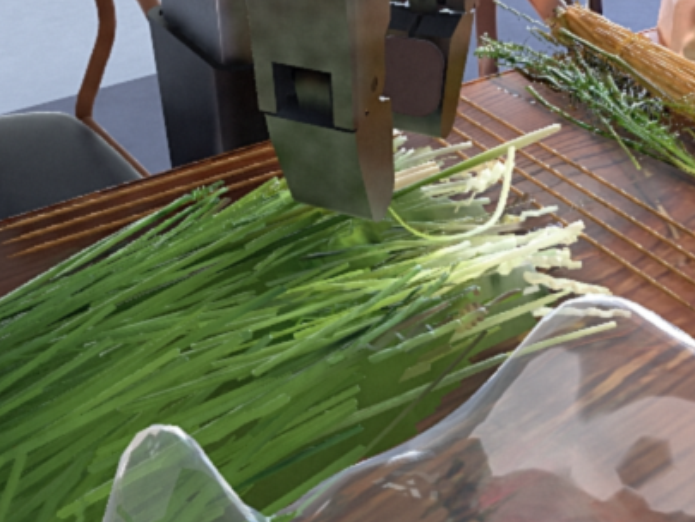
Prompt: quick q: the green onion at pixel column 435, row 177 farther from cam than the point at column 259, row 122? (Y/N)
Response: N

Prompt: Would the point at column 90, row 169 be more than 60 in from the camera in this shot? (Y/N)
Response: N

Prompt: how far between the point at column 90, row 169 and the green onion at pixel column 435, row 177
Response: About 32.3 in

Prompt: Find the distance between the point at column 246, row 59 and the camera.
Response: About 21.0 in

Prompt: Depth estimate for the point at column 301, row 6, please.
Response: About 9.5 in

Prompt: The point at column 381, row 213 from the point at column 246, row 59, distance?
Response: About 10.4 in

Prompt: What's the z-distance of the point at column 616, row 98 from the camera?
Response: About 21.4 in

